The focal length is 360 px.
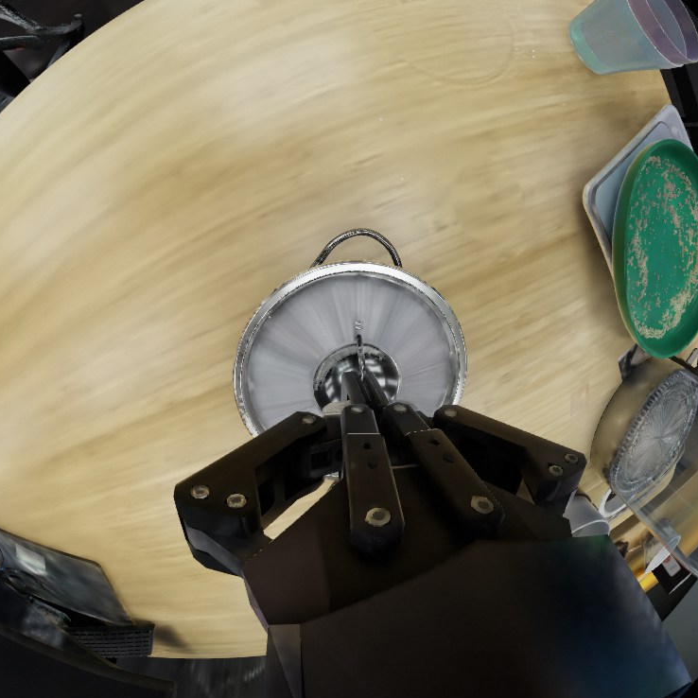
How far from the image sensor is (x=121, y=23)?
138 millimetres

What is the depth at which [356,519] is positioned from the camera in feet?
0.234

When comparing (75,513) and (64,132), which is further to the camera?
(75,513)

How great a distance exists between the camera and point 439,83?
0.189m

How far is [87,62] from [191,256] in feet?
0.582

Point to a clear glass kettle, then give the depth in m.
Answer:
(671,417), 0.229 m

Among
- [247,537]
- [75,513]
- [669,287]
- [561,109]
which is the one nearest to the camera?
[247,537]

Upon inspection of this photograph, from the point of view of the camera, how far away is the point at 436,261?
23.2cm

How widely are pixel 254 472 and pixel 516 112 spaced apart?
0.275 metres

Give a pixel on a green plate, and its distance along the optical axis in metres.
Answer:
(692, 319), 0.241 metres

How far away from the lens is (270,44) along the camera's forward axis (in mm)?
167

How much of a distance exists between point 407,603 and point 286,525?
0.299m

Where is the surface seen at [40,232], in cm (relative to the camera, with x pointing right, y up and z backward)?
(-22.4, 8.9, -18.2)

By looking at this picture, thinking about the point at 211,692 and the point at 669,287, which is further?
the point at 211,692

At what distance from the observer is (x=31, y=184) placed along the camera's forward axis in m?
0.168

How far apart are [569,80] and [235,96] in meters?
0.258

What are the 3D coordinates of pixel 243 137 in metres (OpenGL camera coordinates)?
(-0.061, 0.132, -0.188)

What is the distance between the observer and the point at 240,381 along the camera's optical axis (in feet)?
0.542

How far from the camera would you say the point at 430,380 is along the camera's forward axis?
185 millimetres
